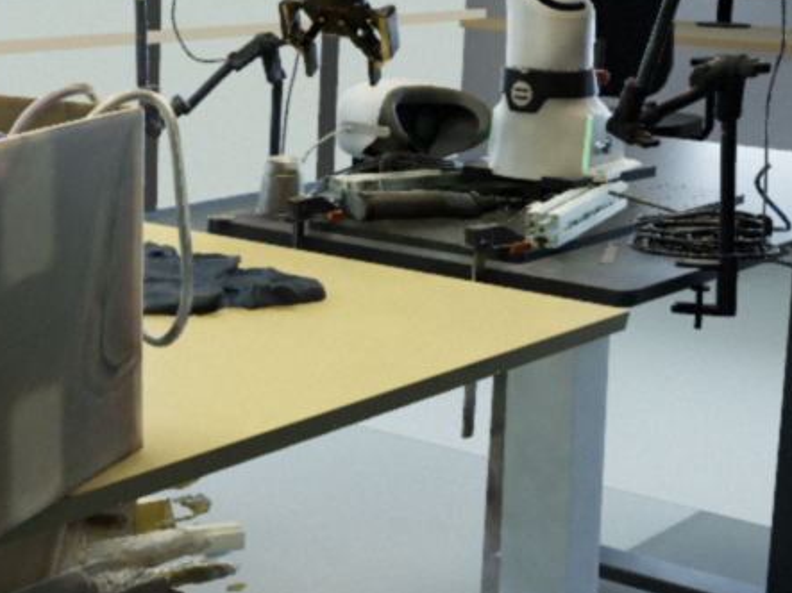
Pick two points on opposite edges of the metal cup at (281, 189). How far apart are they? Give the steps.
Real size: about 8.6 cm
Edge pixels: (277, 217), (287, 155)
Apparent size = sqrt((287 - 277)^2 + (217 - 155)^2) = 63 px
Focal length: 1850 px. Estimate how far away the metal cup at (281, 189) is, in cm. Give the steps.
Distance from the camera = focal length * real size / apparent size = 1850 * 8.6 / 63 = 252.5 cm
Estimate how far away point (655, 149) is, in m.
3.090
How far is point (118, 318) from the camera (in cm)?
132.4
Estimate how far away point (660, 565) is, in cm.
317.1
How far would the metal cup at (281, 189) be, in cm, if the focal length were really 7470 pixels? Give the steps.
Distance from the camera = focal length * real size / apparent size = 7470 * 8.6 / 63 = 1019.7 cm
